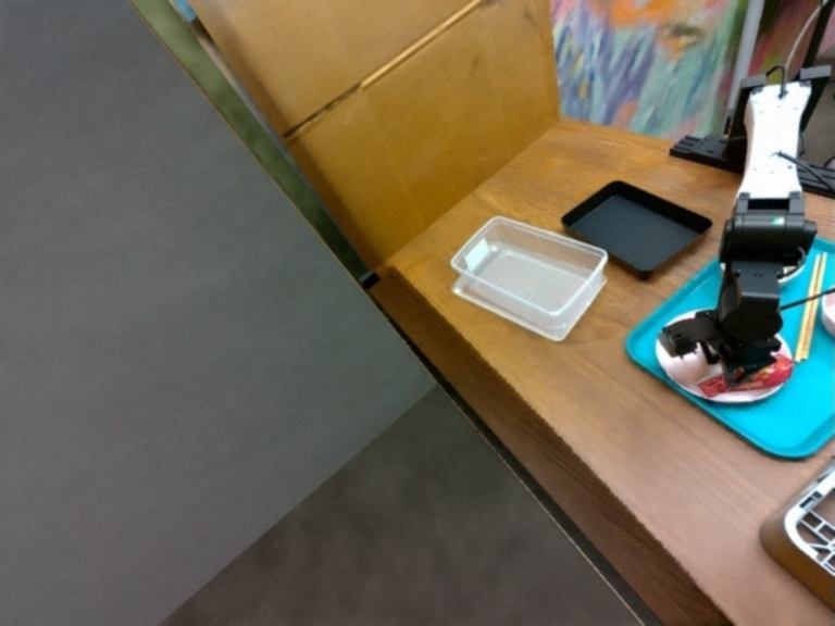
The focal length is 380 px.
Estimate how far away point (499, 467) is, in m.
1.445
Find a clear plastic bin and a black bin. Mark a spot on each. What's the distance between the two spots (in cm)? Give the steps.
Clear plastic bin: at (483, 271), depth ~ 102.0 cm
Black bin: at (642, 225), depth ~ 90.8 cm
Gap across the image ~ 37.1 cm
Depth gap = 102.0 - 90.8 = 11.2 cm
Distance = sqrt(gap across the image**2 + depth gap**2) = sqrt(37.1**2 + 11.2**2) = 38.8 cm
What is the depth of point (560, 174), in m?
1.132
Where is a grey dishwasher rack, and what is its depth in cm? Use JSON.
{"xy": [797, 552], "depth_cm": 45.3}
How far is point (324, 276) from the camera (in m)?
1.151
